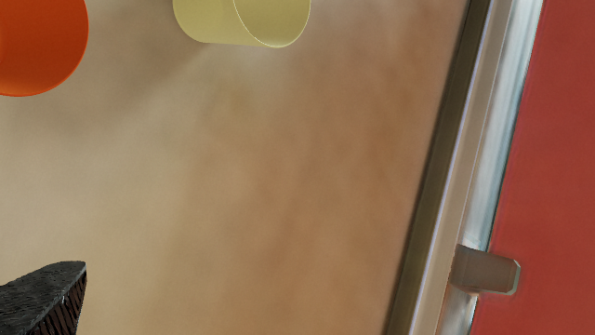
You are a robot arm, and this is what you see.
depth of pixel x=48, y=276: Roughly 169mm
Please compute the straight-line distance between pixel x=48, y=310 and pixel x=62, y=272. Roughly 28mm
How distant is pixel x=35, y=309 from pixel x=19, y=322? Roughly 7mm
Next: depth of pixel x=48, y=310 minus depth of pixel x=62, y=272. Roughly -26mm
